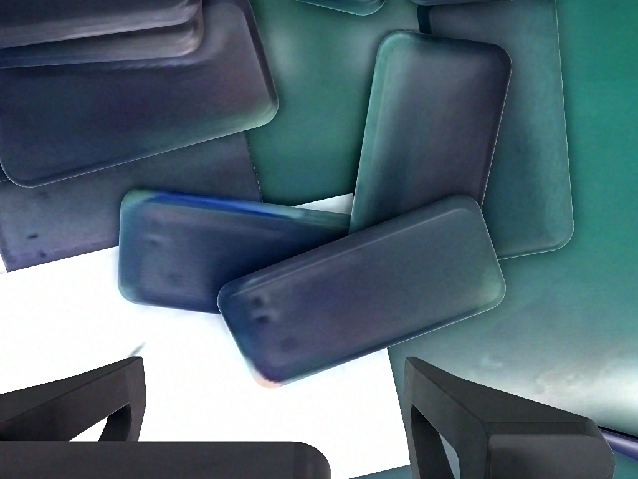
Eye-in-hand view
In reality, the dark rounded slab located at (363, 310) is 5.4 centimetres wide.
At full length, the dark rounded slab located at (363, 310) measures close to 11.8 centimetres.
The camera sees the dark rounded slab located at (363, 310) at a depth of 30.3 centimetres.
